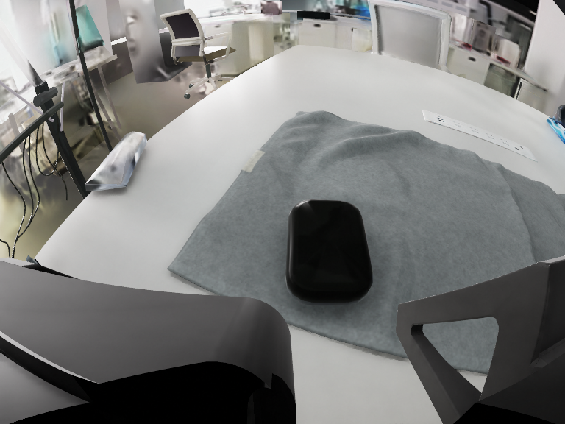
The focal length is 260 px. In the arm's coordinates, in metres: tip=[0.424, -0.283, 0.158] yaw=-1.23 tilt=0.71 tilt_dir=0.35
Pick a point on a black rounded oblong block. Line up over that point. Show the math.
Black rounded oblong block: pixel (332, 277)
Going straight down, the gripper lands at: (287, 359)
Gap right in the image ~ 0.031 m
Gap up in the image ~ 0.049 m
Image right, in the arm's axes = (cos(yaw), sin(yaw)) = (cos(-1.23), sin(-1.23)) = (0.334, -0.942)
Image up, in the arm's axes = (-sin(yaw), cos(yaw)) = (0.942, 0.334)
Move = gap right * image right + gap up * image up = 0.031 * (0.334, -0.942) + 0.049 * (0.942, 0.334) = (0.057, -0.013) m
Target = tip + move = (0.424, -0.283) + (0.057, -0.013) = (0.481, -0.296) m
Distance to move = sqrt(0.057**2 + (-0.013)**2) = 0.058 m
Lined up already (within 0.02 m)? 0.058 >= 0.02, so no
